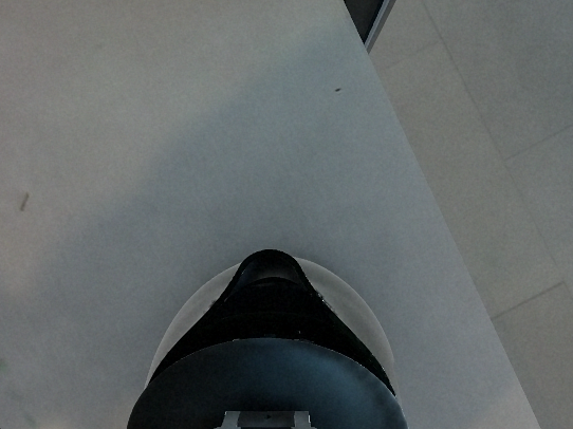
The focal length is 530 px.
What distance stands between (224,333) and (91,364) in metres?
0.247

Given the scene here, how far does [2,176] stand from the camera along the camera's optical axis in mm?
434

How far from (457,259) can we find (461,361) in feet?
0.276

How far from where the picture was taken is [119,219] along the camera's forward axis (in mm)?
434

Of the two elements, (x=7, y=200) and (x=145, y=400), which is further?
(x=7, y=200)

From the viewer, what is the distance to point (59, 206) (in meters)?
0.434

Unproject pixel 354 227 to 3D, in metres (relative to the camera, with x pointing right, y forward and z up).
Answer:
(0.056, 0.434, -0.011)

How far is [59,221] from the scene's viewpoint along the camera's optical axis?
0.434 m

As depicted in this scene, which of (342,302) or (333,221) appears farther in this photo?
(333,221)

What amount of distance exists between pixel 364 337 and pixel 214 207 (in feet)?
0.726

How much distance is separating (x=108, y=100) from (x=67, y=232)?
0.370ft

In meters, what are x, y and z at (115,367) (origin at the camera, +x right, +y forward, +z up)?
(-0.140, 0.434, -0.125)

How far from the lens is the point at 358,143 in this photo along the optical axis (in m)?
0.434

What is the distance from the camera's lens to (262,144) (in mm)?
434

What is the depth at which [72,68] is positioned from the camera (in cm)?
43.4

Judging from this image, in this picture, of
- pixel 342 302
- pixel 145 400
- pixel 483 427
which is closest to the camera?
pixel 145 400

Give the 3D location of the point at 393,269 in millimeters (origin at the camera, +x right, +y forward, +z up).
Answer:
(88, 434, -45)

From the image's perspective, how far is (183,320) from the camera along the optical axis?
0.892 feet

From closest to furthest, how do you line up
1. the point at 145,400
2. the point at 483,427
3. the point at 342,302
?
the point at 145,400
the point at 342,302
the point at 483,427

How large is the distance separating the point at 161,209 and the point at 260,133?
0.335 ft

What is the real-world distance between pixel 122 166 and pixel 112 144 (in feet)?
0.064

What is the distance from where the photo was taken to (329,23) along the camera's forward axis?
43.4cm

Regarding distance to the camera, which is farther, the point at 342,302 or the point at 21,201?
the point at 21,201
